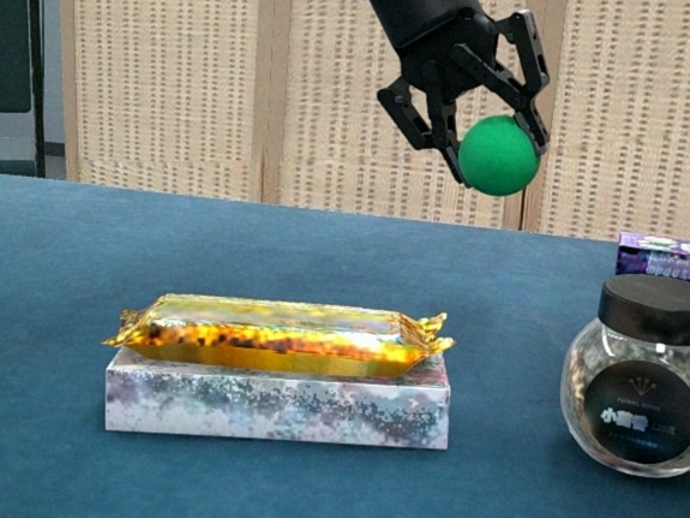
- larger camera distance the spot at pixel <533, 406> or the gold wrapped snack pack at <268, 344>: the spot at pixel <533, 406>
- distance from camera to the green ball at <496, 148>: 65 centimetres
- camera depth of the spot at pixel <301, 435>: 50 centimetres
